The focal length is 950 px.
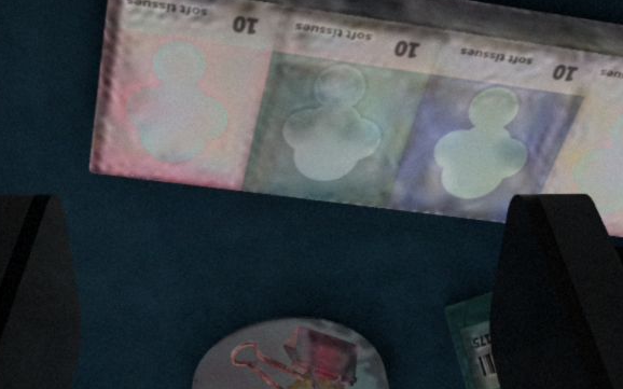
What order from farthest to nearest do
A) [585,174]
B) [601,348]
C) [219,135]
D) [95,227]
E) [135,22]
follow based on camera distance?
[95,227]
[585,174]
[219,135]
[135,22]
[601,348]

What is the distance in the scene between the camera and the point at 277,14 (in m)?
0.313

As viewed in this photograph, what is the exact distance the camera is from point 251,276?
42.3cm

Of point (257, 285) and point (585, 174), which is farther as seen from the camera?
point (257, 285)

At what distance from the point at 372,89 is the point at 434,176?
4.7 cm

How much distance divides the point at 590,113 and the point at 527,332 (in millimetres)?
274

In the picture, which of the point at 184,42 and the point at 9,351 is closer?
the point at 9,351

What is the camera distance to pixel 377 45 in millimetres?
324

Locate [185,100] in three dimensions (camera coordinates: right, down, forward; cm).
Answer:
(-4.4, -3.3, 33.0)

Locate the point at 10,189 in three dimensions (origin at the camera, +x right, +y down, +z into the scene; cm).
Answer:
(-12.2, -0.2, 38.2)

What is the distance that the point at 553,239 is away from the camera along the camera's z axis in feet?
0.285

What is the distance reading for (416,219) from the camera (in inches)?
16.19

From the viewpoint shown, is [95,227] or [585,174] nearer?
[585,174]

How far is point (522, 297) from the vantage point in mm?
93

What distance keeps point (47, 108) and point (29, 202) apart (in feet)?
0.929

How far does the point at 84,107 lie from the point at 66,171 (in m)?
0.032

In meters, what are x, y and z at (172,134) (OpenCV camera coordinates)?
(-0.049, -0.022, 0.338)

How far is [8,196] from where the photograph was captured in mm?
91

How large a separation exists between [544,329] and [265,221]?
1.055ft

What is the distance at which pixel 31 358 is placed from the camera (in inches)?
3.34

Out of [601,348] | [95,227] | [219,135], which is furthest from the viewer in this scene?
[95,227]

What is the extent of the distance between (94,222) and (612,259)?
33.3cm

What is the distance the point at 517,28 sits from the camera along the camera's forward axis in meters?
0.337
